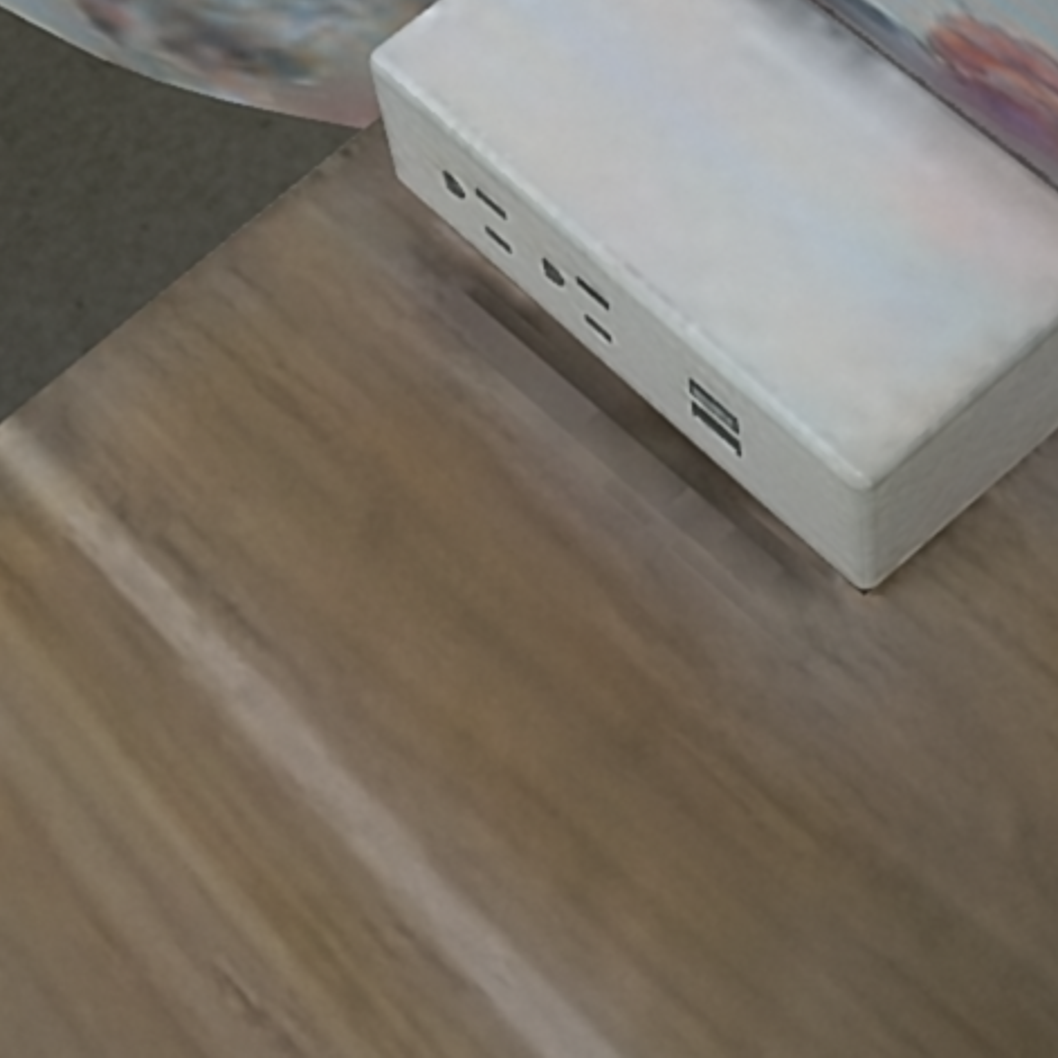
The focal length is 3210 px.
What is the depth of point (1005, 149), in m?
0.631
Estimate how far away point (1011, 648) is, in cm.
60.2
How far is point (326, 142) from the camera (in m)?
1.758
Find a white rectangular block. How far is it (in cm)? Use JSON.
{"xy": [881, 331], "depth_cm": 58.8}
